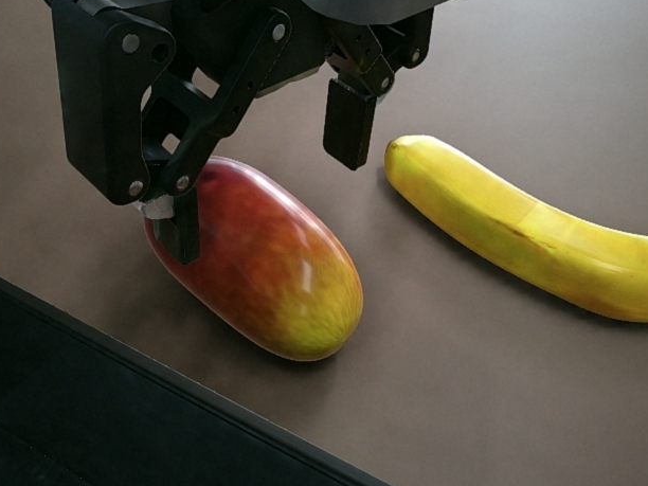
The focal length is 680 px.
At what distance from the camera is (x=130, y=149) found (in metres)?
0.197

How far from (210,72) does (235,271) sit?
9.8cm

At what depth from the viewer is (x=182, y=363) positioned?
0.307 meters

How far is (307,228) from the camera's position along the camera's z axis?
29.7cm

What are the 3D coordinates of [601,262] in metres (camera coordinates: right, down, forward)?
(0.129, 0.009, 0.315)

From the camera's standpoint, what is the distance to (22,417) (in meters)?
0.258

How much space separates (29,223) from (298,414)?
183 mm

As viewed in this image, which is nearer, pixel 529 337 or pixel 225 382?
pixel 225 382

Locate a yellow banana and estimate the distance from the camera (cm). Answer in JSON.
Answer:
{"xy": [513, 219], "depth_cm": 33.1}

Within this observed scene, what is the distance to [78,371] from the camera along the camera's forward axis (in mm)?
207

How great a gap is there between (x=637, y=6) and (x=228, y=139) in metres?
0.394

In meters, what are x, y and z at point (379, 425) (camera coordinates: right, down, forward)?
(0.024, 0.078, 0.291)

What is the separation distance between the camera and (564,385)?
31.0 centimetres

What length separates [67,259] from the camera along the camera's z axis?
0.347 meters

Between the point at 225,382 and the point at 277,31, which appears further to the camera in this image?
the point at 225,382

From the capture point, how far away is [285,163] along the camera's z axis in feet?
1.347

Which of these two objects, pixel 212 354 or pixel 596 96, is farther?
pixel 596 96
